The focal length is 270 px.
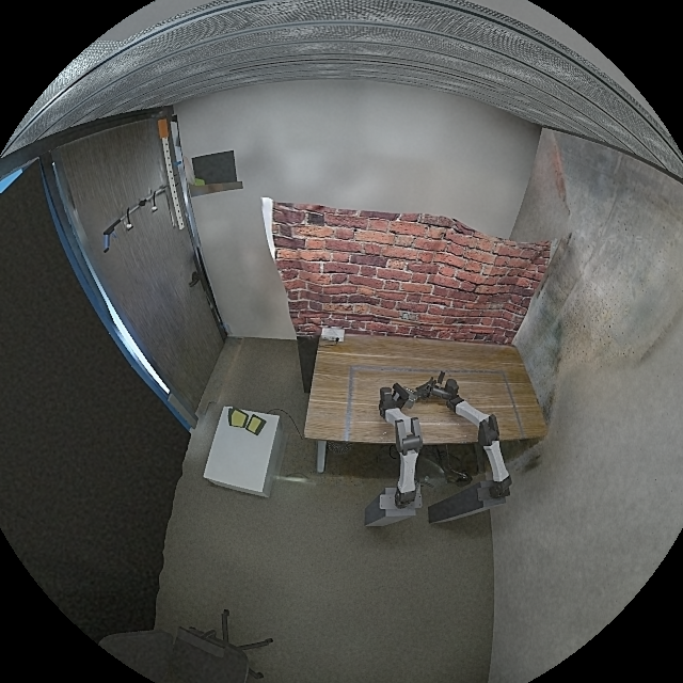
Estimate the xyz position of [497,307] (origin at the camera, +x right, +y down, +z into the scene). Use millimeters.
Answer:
(1030, -221, 1552)

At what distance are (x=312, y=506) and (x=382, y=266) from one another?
5.710ft

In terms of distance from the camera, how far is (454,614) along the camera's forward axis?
1104 mm

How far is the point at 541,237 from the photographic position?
1.401 metres

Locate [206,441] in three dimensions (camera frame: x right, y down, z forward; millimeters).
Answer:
(-1186, 876, 2039)

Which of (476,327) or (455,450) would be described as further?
(455,450)

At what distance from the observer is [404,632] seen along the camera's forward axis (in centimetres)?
104.3

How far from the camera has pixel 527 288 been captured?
4.633 feet

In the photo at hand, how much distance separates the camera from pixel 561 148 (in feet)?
3.214

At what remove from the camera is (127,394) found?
49.51 inches

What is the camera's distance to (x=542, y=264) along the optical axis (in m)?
1.259

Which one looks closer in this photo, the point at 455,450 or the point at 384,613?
the point at 384,613

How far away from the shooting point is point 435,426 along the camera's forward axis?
4.349 feet

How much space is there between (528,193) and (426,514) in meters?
2.585

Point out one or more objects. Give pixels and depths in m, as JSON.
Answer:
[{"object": "large white block", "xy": [241, 445], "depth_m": 1.815}]

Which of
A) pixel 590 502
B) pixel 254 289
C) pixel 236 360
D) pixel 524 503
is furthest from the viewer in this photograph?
pixel 236 360

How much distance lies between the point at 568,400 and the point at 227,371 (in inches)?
112.15

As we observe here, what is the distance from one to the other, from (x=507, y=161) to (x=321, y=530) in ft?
9.877
